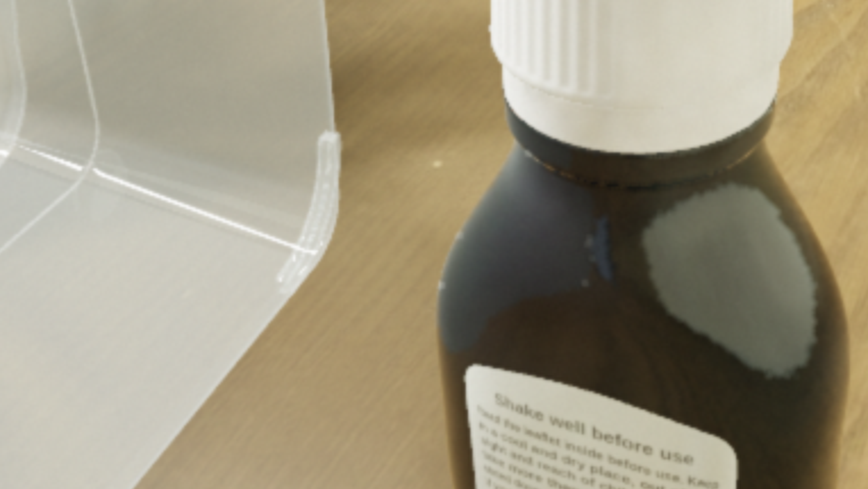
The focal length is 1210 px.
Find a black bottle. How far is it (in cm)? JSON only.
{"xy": [714, 344], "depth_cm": 12.9}
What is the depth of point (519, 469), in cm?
15.5
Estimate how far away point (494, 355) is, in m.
0.14
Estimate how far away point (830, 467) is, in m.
0.15
